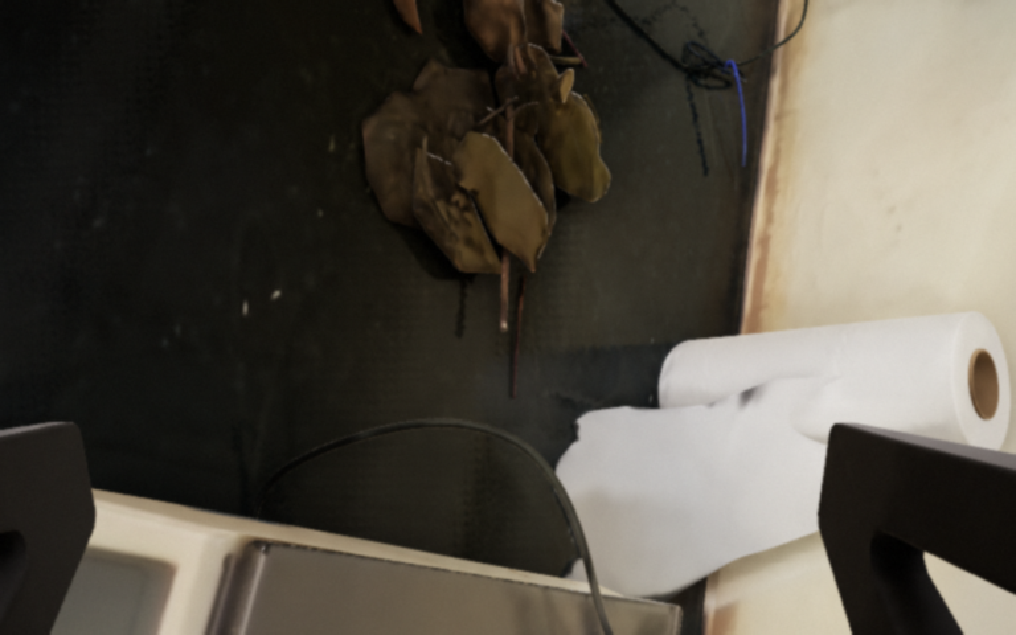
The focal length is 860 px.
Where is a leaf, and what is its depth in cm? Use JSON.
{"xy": [494, 33], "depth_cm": 48.5}
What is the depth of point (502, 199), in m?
0.467
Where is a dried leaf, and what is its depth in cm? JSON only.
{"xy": [498, 191], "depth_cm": 46.6}
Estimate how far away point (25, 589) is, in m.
0.091
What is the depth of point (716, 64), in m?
0.647
